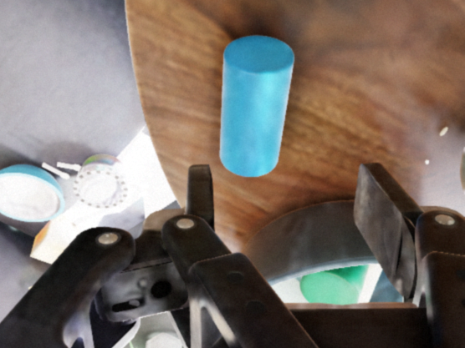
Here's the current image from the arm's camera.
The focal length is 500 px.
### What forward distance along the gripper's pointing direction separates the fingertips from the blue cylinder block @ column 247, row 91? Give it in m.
0.049 m in the pointing direction.

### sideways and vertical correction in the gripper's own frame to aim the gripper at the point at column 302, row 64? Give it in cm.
Go 1.9 cm right and 2.5 cm up.

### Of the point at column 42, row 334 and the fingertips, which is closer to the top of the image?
The fingertips are closer to the top edge than the point at column 42, row 334.

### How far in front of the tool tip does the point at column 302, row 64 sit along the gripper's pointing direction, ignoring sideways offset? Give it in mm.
Around 78 mm forward.

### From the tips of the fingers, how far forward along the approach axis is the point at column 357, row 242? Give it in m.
0.056 m more.

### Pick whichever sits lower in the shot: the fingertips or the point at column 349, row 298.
The point at column 349, row 298 is lower in the shot.

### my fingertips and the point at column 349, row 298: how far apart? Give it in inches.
It measures 4.1 in.

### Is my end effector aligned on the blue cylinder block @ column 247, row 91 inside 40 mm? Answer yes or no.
yes

